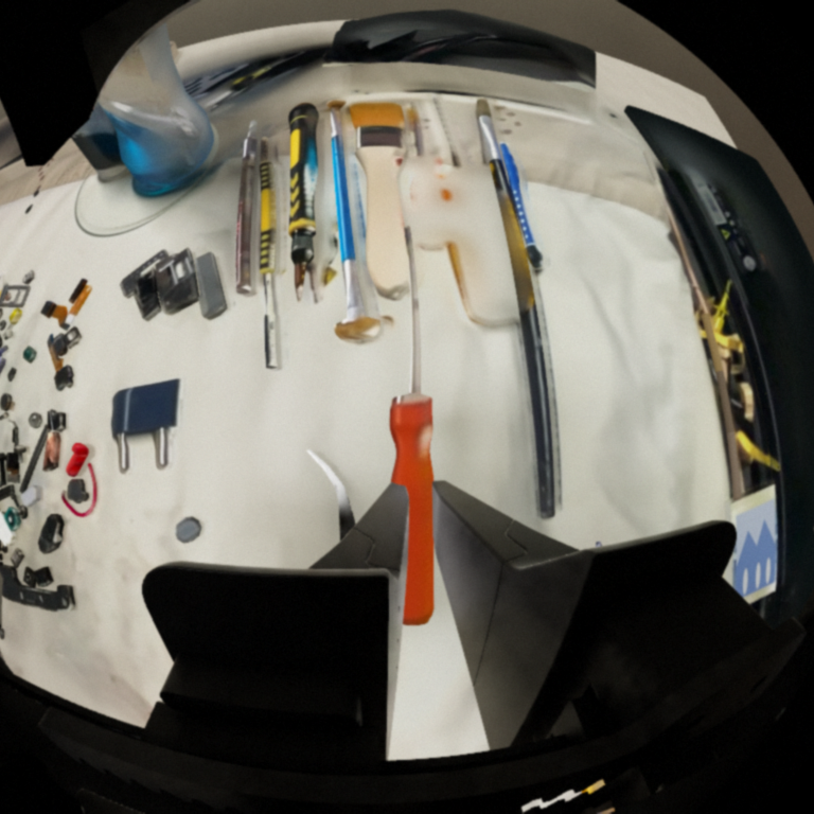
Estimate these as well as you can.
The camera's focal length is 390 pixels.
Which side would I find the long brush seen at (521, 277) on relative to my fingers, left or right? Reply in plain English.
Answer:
The side of the gripper that the long brush seen at (521, 277) is on is the right.
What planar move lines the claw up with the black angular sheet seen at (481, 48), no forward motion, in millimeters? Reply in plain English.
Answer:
Before approaching the black angular sheet, the arm must first move 63 mm right and 239 mm up.
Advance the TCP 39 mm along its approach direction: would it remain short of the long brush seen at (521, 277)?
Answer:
Yes
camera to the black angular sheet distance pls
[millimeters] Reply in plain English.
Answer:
In this image, the depth of the black angular sheet is roughly 176 mm.
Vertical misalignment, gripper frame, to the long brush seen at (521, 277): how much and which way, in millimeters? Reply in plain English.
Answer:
Relative to where the jaws point in the wrist view, the long brush seen at (521, 277) is 68 mm up.
